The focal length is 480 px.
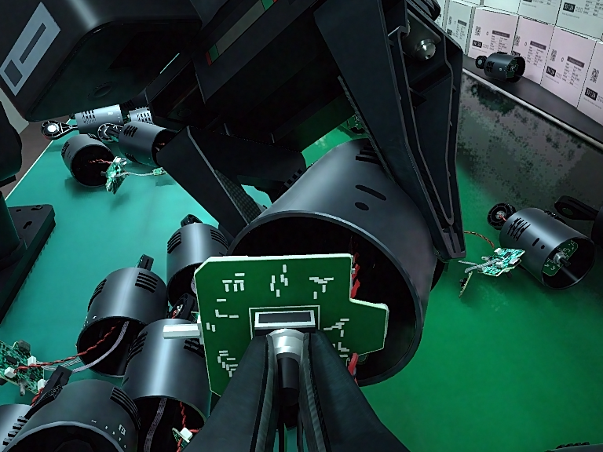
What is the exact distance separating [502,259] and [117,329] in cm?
34.3

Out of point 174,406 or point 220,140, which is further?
point 174,406

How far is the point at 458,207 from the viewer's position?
15.5 centimetres

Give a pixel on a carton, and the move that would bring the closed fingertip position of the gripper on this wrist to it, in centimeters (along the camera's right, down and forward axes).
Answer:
(528,47), offset (50.2, -41.9, 95.4)

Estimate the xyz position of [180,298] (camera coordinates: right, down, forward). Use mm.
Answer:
(-93, 56, 371)

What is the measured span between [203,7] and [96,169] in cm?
52.9

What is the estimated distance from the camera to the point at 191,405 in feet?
0.893

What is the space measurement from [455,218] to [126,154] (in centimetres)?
59.1

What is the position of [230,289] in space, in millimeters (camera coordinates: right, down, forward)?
(-14, 13, 96)

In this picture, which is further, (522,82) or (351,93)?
(522,82)

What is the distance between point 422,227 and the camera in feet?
0.437

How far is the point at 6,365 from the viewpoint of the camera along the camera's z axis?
31.7 centimetres

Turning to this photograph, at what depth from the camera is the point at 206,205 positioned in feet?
0.572

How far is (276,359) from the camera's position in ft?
0.298

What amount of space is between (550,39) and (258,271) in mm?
1094

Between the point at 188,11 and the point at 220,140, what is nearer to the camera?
the point at 188,11

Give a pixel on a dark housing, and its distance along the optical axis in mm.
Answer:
(557, 263), 443 mm

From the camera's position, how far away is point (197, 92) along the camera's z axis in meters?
0.178

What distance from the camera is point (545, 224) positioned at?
0.442 m
